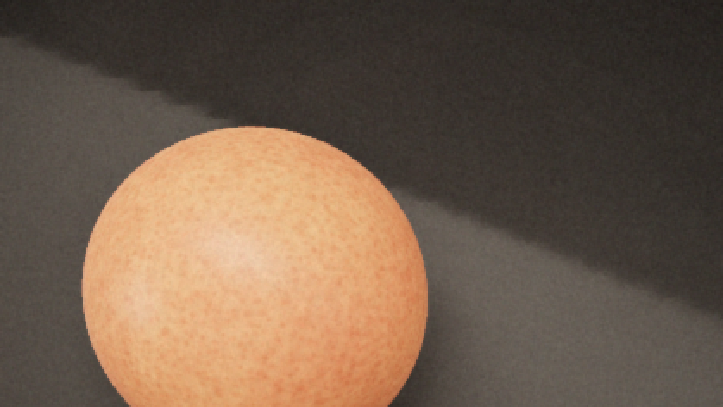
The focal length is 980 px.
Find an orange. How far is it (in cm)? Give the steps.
Location: (220, 326)
Edges: (82, 294), (427, 294)
Span in pixels = 427 - 82 = 345 px
Real span ≈ 7.2 cm
Distance from the camera = focal length × real span / span in pixels = 980 × 7.2 / 345 = 20.5 cm
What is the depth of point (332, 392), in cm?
19.8
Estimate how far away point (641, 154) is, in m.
0.277
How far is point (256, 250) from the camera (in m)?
0.189
